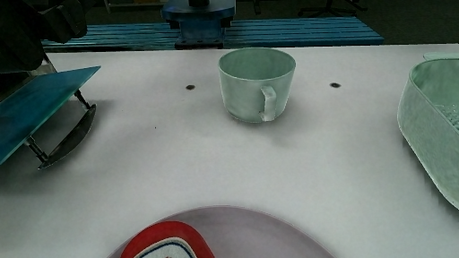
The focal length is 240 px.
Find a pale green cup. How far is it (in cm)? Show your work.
Position in the image: (252, 100)
Endpoints: (220, 85), (291, 85)
Apparent span = 291 - 220 = 71 px
Physical span ~ 11.3 cm
Distance = focal length * physical span / apparent span = 240 * 11.3 / 71 = 38.2 cm
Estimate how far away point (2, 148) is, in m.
0.286
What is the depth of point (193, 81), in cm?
53.0
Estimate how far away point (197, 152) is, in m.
0.358
